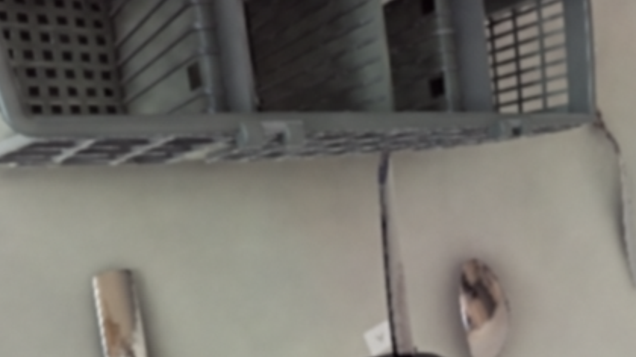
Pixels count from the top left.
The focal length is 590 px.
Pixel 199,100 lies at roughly 0.20 m from the camera.
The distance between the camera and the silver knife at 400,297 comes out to 0.10 m.
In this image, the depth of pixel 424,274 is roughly 0.34 m.
